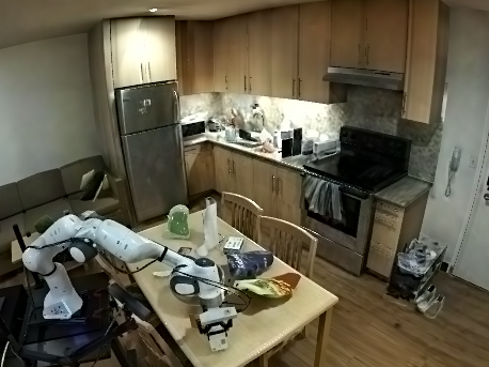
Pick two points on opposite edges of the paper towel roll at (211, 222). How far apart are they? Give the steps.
Real span: about 32.4 cm
Opposite edges: (204, 255), (216, 202)
Span in pixels = sqrt((216 - 204)^2 + (255 - 202)^2) = 54 px
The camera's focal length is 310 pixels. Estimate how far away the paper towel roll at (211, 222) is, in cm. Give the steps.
Distance from the camera = focal length * real span / span in pixels = 310 * 32.4 / 54 = 186.0 cm
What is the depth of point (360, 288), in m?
2.683
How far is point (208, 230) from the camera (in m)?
1.834
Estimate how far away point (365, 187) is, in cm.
245.8
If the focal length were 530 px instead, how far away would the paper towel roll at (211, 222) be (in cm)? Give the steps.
Distance from the camera = focal length * real span / span in pixels = 530 * 32.4 / 54 = 318.0 cm
